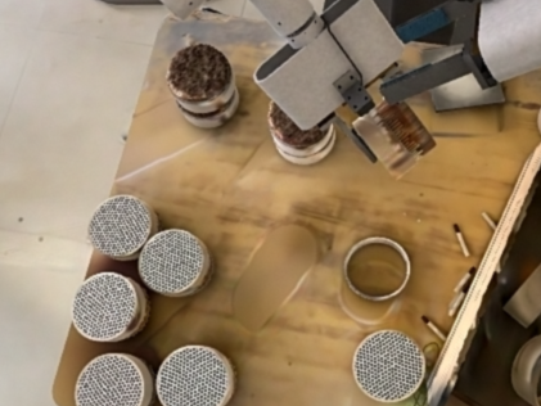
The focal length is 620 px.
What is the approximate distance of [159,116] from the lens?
1.057m

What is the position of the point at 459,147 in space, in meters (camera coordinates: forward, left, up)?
(0.961, -0.302, 0.089)

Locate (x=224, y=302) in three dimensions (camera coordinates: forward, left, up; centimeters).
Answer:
(96.1, 6.8, -15.1)

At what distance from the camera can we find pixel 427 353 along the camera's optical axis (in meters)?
0.893

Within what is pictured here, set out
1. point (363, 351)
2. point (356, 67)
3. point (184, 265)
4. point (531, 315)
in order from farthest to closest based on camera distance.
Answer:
1. point (184, 265)
2. point (363, 351)
3. point (531, 315)
4. point (356, 67)

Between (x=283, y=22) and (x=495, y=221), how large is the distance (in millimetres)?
472

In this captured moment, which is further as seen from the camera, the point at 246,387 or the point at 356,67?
the point at 246,387

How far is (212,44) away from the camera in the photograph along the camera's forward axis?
107.6 centimetres

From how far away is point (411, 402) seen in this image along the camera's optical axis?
0.881 m

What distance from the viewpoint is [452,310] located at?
0.896 m

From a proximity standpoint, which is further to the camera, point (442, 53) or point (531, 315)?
point (442, 53)

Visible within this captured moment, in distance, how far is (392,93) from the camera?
1.823 feet

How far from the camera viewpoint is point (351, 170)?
38.61 inches

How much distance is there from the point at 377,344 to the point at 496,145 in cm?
37.1

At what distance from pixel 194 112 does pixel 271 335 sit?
36.6 cm

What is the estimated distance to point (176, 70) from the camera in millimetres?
954

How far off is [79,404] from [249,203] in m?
0.374
